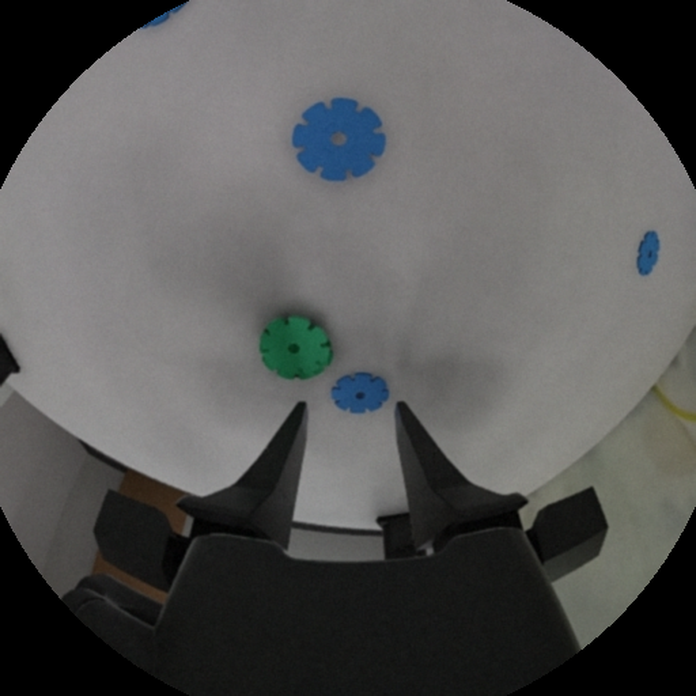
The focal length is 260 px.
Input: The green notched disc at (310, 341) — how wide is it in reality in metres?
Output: Approximately 0.029 metres.
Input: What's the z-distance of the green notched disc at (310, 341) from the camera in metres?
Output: Approximately 0.119 metres.
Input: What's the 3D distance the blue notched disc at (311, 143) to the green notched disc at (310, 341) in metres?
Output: Approximately 0.084 metres.
